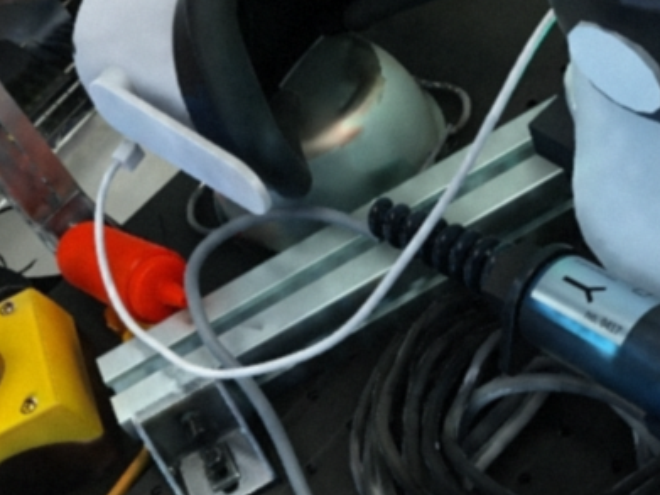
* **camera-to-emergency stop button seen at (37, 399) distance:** 51.5 centimetres
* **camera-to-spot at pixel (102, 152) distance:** 179.3 centimetres
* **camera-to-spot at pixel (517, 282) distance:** 43.7 centimetres
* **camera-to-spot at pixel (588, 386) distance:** 45.0 centimetres
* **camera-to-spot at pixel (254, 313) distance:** 52.4 centimetres
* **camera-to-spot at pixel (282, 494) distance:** 50.0 centimetres
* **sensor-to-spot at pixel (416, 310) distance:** 52.4 centimetres
